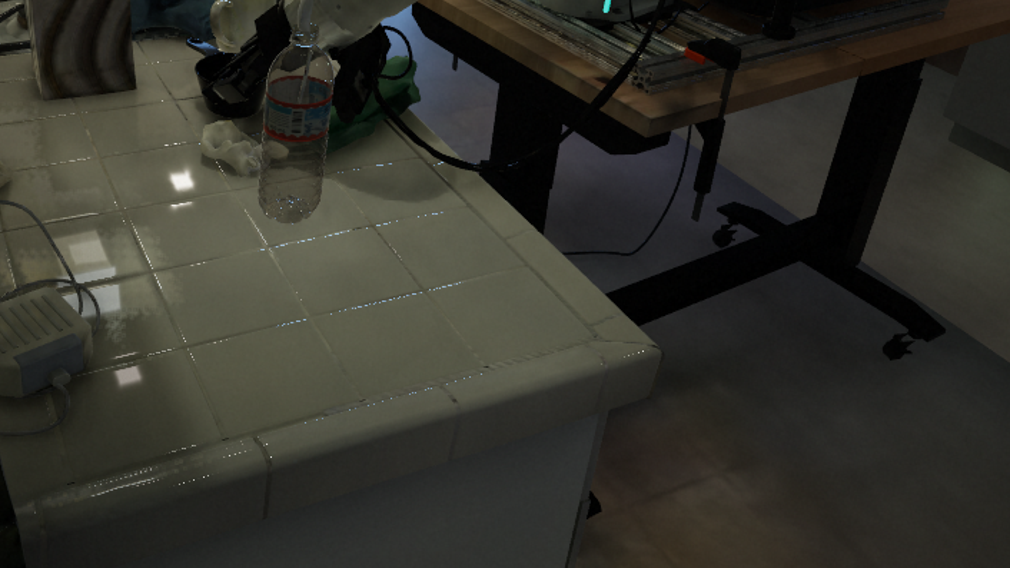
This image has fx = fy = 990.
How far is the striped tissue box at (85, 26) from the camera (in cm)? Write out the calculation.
Real size ≈ 11.9 cm
Edges: (28, 33), (131, 22)
Size in pixels = √((131 − 28)² + (33 − 22)²) = 104 px
Depth = focal length × real size ÷ size in pixels = 990 × 11.9 ÷ 104 = 113.3 cm
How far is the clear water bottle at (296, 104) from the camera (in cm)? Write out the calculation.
Real size ≈ 19.1 cm
Edges: (284, 223), (305, 31)
Size in pixels = √((305 − 284)² + (223 − 31)²) = 193 px
Depth = focal length × real size ÷ size in pixels = 990 × 19.1 ÷ 193 = 98.0 cm
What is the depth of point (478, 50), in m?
1.632
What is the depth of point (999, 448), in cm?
207.6
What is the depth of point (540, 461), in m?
0.899
